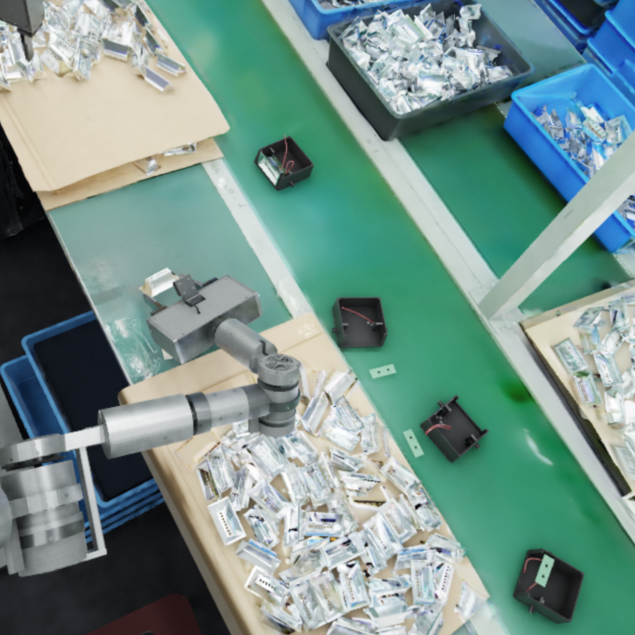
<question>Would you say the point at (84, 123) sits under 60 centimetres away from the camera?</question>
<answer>No.</answer>
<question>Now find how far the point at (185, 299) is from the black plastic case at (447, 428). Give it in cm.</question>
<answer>48.1 centimetres.</answer>
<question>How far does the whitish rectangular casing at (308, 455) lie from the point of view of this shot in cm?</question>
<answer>108.7 centimetres.</answer>
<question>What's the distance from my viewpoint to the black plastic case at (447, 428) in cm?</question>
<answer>114.6 centimetres.</answer>
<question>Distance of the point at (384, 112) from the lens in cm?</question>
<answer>140.2 centimetres.</answer>
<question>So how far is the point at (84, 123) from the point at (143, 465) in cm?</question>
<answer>69.2 centimetres.</answer>
